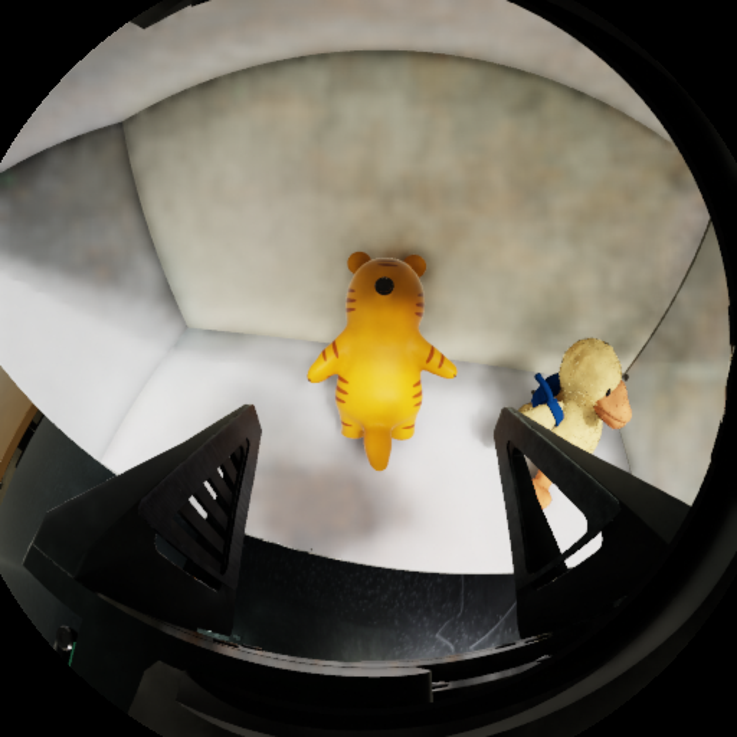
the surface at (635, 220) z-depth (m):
0.139
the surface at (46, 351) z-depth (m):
0.130
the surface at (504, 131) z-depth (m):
0.130
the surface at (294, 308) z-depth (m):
0.277
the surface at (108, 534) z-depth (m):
0.029
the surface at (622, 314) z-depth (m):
0.202
